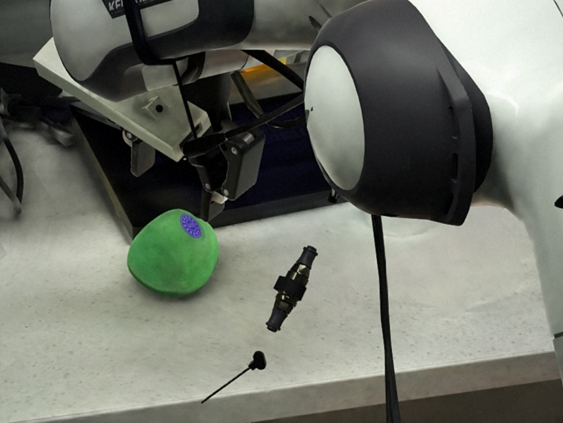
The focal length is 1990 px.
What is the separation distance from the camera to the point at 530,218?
871mm

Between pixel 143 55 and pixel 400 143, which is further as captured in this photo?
pixel 143 55

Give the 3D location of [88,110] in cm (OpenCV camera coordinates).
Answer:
(-17.5, -9.2, 180.3)

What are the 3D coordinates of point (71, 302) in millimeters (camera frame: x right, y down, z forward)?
(-172, 74, 1631)

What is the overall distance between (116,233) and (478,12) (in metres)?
0.850

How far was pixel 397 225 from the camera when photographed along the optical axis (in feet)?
5.640

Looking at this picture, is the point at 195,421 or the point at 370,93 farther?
the point at 195,421

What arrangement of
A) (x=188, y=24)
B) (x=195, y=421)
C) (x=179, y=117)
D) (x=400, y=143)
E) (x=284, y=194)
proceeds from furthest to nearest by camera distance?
(x=284, y=194), (x=195, y=421), (x=179, y=117), (x=188, y=24), (x=400, y=143)

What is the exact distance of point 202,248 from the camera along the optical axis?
1.622 meters

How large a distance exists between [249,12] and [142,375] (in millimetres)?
513

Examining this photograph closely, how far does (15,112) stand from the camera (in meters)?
1.874

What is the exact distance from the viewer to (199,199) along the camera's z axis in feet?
5.679

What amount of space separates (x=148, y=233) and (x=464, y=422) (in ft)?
1.114

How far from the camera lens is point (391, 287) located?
1637 mm

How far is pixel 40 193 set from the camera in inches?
70.13

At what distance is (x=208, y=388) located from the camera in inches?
60.02

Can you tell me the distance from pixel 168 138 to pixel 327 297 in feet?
1.027
